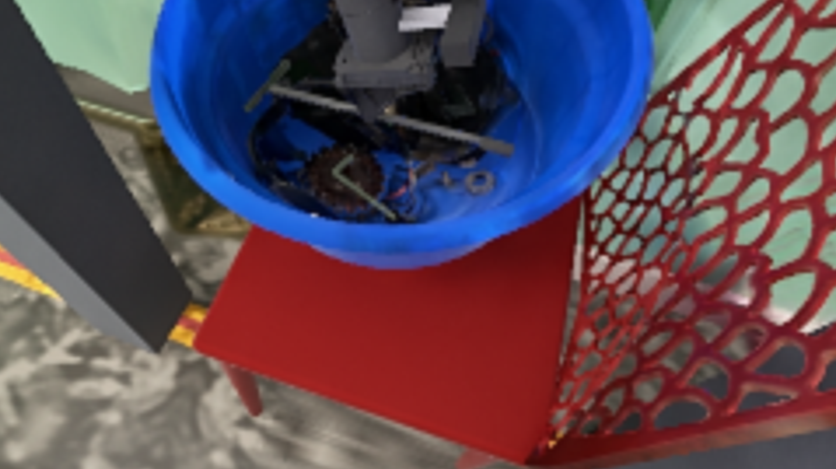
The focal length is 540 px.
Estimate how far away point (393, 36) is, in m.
0.498
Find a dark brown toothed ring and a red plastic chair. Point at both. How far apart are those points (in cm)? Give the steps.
Dark brown toothed ring: at (358, 169), depth ≈ 72.4 cm
Red plastic chair: at (292, 316), depth ≈ 66.9 cm
Offset across the image ≈ 20.5 cm
Depth offset = 72.4 - 66.9 = 5.5 cm
Distance = √(offset across the image² + depth offset²) = √(20.5² + 5.5²) = 21.2 cm
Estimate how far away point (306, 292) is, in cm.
68.7
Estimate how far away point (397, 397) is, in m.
0.623
